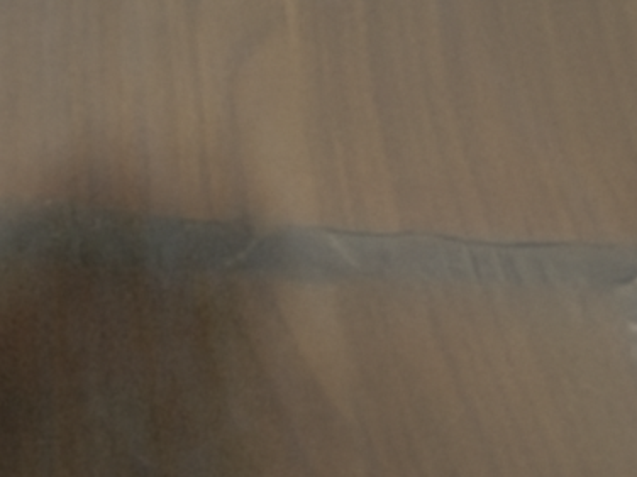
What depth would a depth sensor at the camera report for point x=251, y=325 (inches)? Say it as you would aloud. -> seventeen inches
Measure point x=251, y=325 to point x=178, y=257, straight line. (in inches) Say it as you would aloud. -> one inch
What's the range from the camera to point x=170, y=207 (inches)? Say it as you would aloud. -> eighteen inches
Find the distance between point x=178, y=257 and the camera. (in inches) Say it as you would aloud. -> eighteen inches
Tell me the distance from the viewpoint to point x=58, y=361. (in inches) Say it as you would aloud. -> sixteen inches
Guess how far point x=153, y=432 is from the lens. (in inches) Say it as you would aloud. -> sixteen inches
